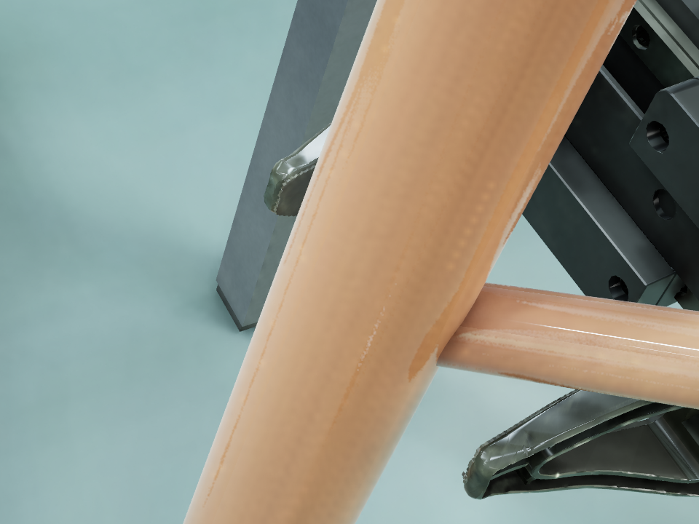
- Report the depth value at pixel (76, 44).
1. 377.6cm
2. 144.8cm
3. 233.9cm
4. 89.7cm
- 2. 144.8cm
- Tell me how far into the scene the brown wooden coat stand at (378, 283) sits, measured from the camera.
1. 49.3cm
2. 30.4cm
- 2. 30.4cm
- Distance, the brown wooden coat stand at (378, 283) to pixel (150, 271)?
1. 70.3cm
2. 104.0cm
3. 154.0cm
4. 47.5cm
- 2. 104.0cm
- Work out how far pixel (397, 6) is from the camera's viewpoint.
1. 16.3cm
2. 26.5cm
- 2. 26.5cm
